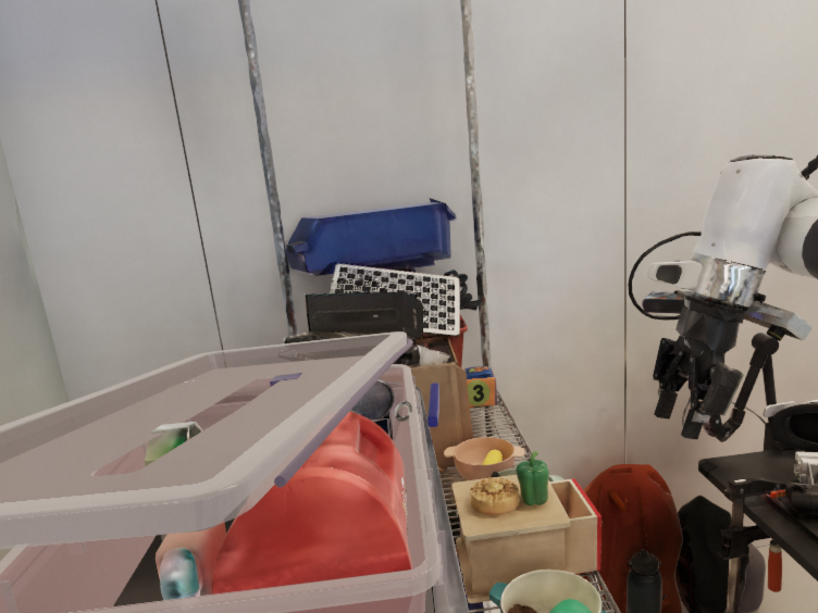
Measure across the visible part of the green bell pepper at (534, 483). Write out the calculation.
True size ≈ 6.7 cm
Edge pixels: (529, 459), (539, 505)
Size in pixels = √((539 - 529)² + (505 - 459)²) = 47 px
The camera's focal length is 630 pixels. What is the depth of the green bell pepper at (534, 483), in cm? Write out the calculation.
Depth = focal length × true size / size in pixels = 630 × 6.7 / 47 = 89.8 cm
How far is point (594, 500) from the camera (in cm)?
173.7
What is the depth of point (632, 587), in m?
1.646
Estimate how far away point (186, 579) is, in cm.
42.8
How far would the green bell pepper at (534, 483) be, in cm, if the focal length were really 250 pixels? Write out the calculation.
Depth = focal length × true size / size in pixels = 250 × 6.7 / 47 = 35.6 cm
